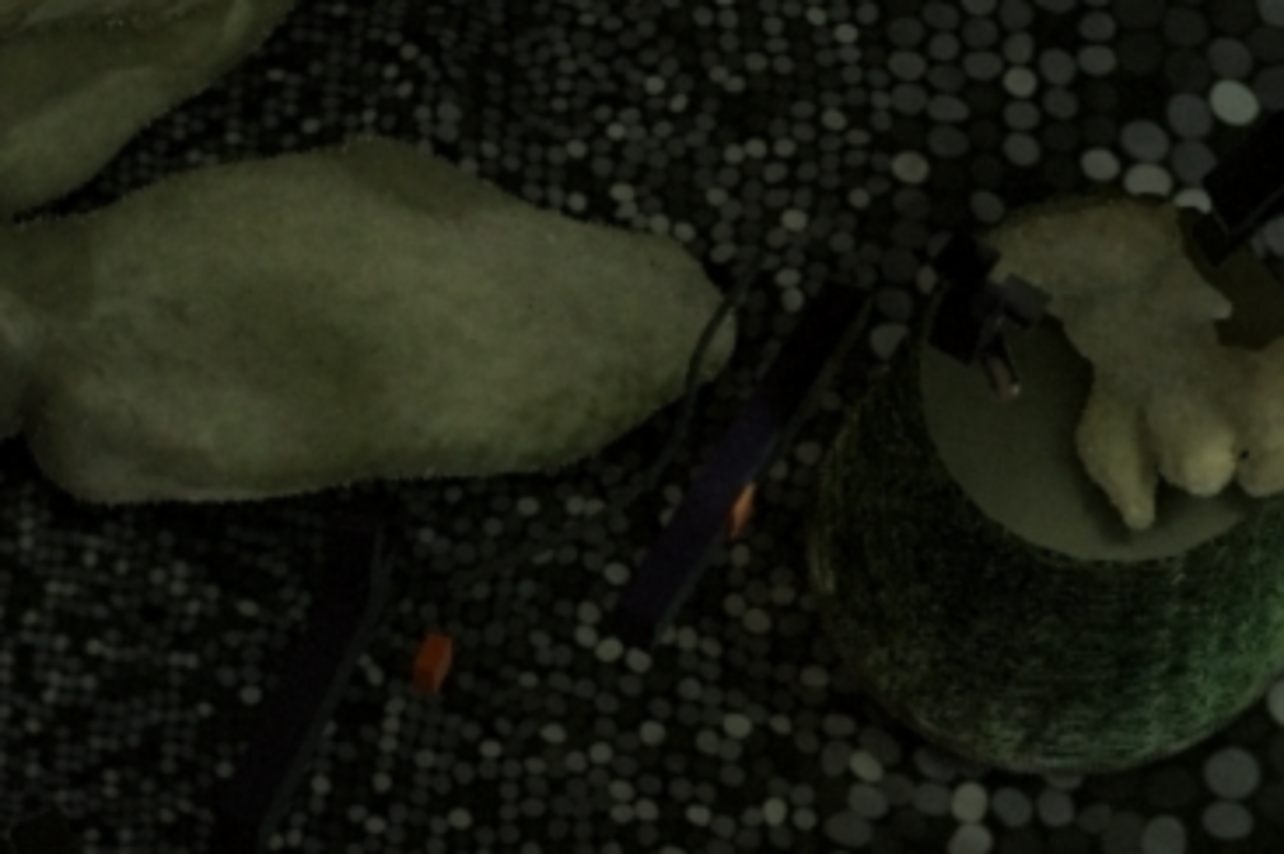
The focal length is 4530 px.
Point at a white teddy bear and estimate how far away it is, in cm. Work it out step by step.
Pixel: (1191, 432)
Edges: (1095, 207), (1236, 478)
Size in the image = sqrt((1236 - 1095)^2 + (478 - 207)^2) = 305 px
Actual size: about 14.3 cm
Depth = focal length * actual size / size in the image = 4530 * 14.3 / 305 = 212.4 cm
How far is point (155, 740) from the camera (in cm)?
238.5
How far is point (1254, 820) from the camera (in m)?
2.417
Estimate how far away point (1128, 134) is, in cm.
255.4
